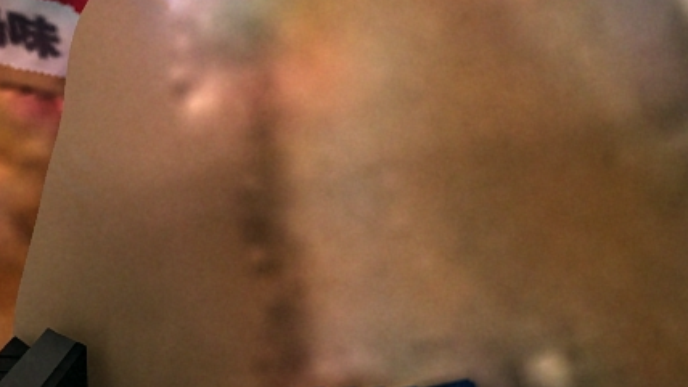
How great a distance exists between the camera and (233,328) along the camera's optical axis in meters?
0.12

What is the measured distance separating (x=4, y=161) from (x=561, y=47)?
0.373ft

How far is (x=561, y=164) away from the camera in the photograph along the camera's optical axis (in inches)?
4.44

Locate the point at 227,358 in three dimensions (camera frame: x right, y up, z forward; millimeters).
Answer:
(-14, -20, 123)

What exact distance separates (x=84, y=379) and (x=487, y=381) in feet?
0.16

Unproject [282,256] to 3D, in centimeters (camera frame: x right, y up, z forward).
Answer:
(-0.7, -0.7, 11.9)

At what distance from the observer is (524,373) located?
0.394 feet

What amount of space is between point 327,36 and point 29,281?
54mm

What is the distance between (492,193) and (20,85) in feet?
0.33

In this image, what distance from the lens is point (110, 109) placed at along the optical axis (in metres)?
0.12

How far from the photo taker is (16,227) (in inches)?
7.55

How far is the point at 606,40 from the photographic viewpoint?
4.33 inches

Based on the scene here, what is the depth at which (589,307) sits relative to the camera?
119 mm

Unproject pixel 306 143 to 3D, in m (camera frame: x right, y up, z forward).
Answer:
(-0.004, 0.006, 0.115)

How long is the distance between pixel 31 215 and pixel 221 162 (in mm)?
87

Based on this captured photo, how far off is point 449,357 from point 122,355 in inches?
1.53

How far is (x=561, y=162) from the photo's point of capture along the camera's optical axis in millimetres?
113

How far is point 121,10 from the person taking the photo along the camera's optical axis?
0.400 feet
